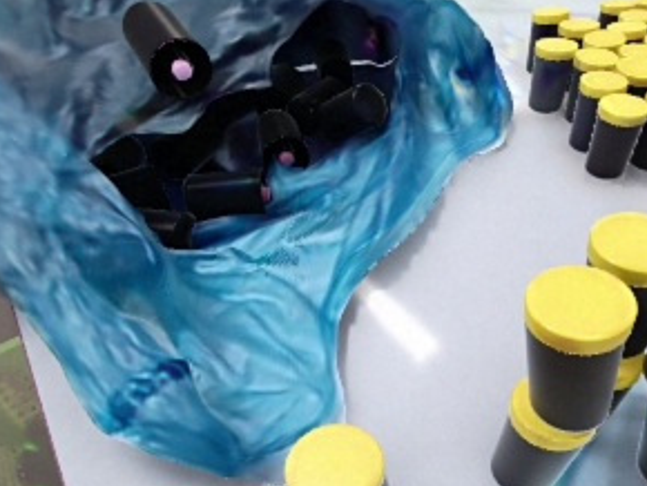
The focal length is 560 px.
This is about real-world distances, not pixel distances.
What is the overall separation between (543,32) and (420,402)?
0.374 meters

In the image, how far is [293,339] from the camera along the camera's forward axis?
277 mm

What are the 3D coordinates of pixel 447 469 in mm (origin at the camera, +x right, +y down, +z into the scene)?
(52, 96, 220)

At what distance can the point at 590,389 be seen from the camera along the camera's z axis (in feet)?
0.495

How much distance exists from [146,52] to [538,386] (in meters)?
0.251

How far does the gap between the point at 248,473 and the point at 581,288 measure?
0.489 feet

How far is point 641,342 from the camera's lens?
182mm

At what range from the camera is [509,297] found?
29.7cm

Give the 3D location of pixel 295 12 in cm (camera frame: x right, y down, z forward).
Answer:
(-1.0, -13.2, 38.0)

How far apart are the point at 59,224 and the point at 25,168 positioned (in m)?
0.030

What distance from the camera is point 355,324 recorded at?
297mm

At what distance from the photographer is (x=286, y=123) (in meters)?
0.415

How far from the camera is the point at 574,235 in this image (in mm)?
334

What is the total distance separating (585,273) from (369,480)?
94mm

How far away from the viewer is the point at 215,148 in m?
0.436

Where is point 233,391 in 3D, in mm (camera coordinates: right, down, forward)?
(-39, 69, 262)

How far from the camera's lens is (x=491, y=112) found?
1.450 ft
